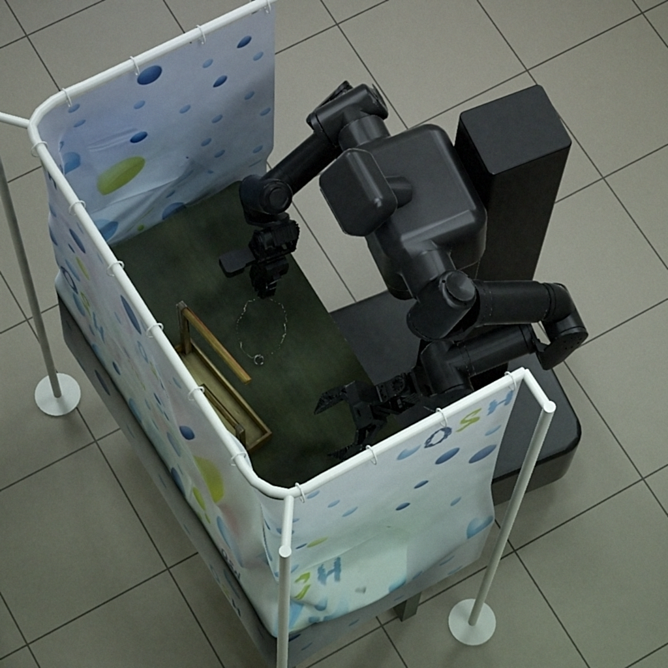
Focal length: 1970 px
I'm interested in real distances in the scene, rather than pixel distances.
The spot at column 591, row 2 to the spot at column 9, row 301, how far? 1.91 metres
The spot at column 24, row 448 to the spot at column 254, row 324, how far? 0.96 metres
The spot at column 14, row 385 to the spot at column 16, row 420, how far? 0.10 metres
